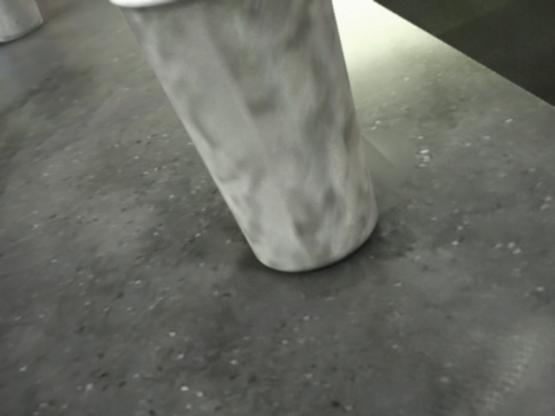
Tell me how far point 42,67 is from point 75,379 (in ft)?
1.593

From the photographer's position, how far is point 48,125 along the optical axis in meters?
0.636

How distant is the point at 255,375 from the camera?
32.4 cm

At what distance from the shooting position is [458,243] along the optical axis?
13.79 inches

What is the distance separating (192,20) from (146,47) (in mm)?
32

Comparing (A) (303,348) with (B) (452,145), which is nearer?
(A) (303,348)

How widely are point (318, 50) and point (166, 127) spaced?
0.857 feet

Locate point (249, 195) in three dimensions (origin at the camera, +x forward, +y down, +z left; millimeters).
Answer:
(343, -6, 12)

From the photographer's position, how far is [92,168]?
0.541 m

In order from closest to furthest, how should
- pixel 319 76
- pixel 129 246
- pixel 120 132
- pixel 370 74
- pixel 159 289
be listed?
pixel 319 76 < pixel 159 289 < pixel 129 246 < pixel 370 74 < pixel 120 132

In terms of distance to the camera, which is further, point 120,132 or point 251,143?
point 120,132

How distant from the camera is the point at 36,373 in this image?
373 mm

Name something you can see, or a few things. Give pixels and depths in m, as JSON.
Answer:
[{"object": "white cup", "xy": [294, 136], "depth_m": 0.322}]

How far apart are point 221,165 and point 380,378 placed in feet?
0.367

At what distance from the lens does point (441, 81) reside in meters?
0.479

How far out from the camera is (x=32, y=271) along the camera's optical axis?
453 mm

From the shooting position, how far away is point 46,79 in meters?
0.735

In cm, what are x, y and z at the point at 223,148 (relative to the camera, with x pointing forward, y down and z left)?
(32.8, -2.5, 2.3)
